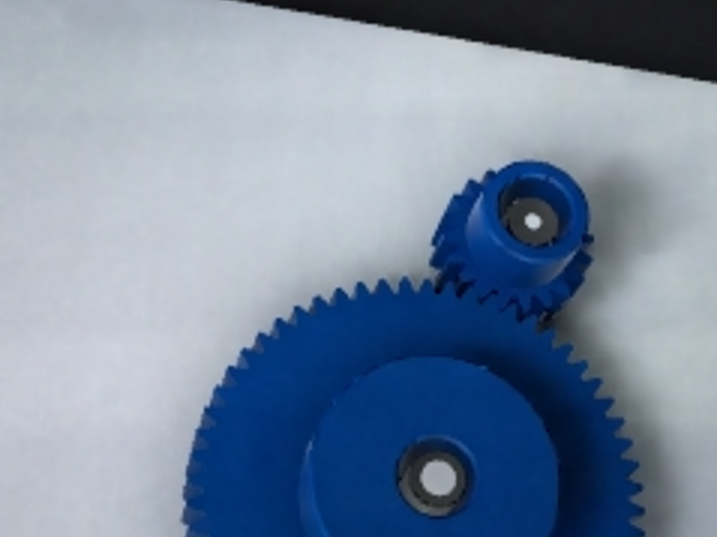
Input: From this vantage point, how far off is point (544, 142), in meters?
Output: Point (544, 142) sits about 0.263 meters away.
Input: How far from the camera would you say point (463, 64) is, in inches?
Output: Somewhere near 10.4 inches.
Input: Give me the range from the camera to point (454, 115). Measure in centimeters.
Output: 26.2 centimeters from the camera.
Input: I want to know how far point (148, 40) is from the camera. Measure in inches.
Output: The camera is 10.2 inches from point (148, 40).
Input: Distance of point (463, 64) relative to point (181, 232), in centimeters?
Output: roughly 5.3 centimeters
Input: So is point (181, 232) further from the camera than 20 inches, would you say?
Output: No.
